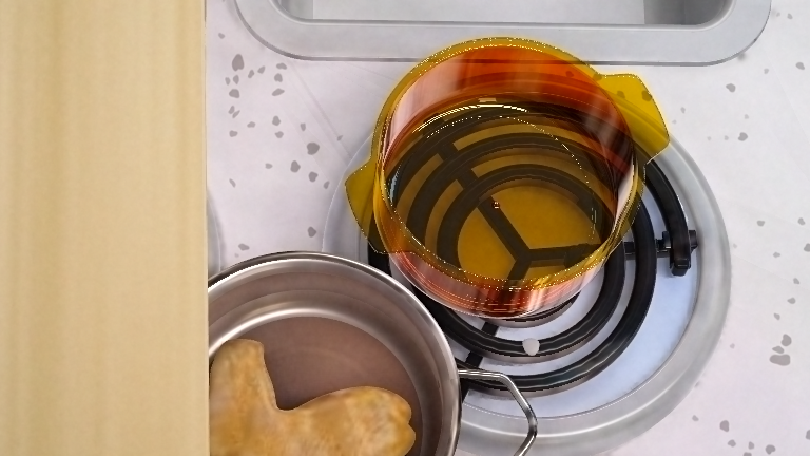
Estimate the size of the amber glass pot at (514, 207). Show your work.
True size ≈ 8.9 cm
Edge pixels: (438, 302), (564, 50)
Size in pixels = √((564 - 438)² + (302 - 50)²) = 282 px
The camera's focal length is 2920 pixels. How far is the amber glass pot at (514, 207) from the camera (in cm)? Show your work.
Distance = focal length · true size / size in pixels = 2920 · 8.9 / 282 = 92.2 cm
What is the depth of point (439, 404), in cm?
91.5
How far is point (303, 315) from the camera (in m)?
0.929
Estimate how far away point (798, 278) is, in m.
0.962
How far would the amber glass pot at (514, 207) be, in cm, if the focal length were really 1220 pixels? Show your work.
Distance = focal length · true size / size in pixels = 1220 · 8.9 / 282 = 38.5 cm
